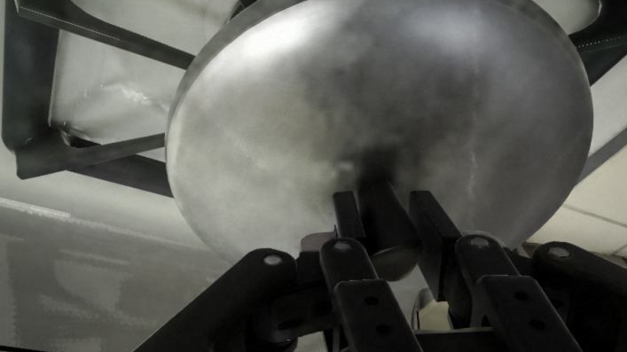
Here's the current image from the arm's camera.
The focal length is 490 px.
Distance between the stove grate seen at (24, 83) and point (13, 156) please
In centimeters, please. Return JSON.
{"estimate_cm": 6.7}
What's the z-distance of the stove grate seen at (24, 83) from the camera? In centimeters, please. Return JSON.
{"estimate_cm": 22.9}
What's the spatial distance between point (393, 166) and point (277, 230)? In centimeters, please. Return JSON.
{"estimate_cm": 5.4}
